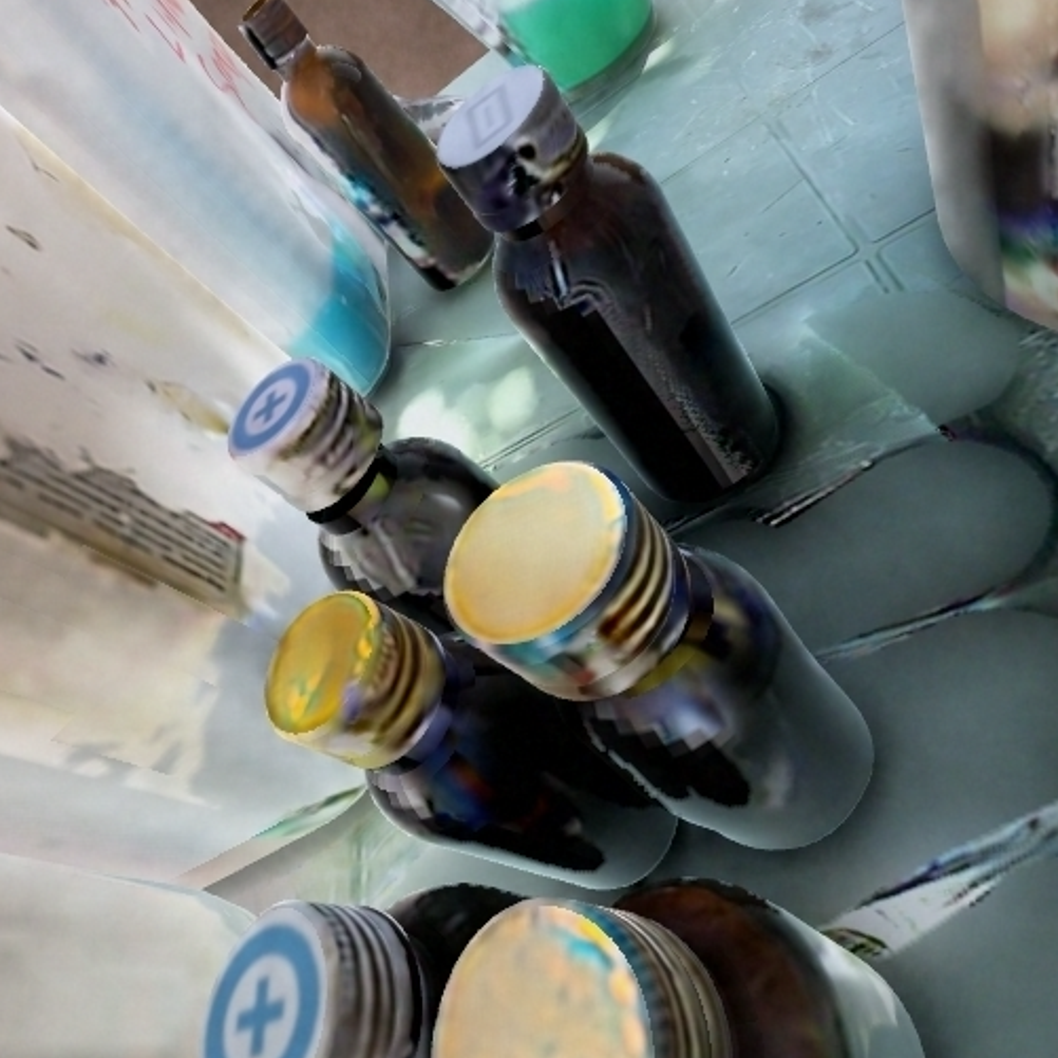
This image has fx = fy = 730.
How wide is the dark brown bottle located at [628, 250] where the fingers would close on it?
Just about 4.4 centimeters.
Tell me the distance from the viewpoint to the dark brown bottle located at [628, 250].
Close to 16.1 centimeters.
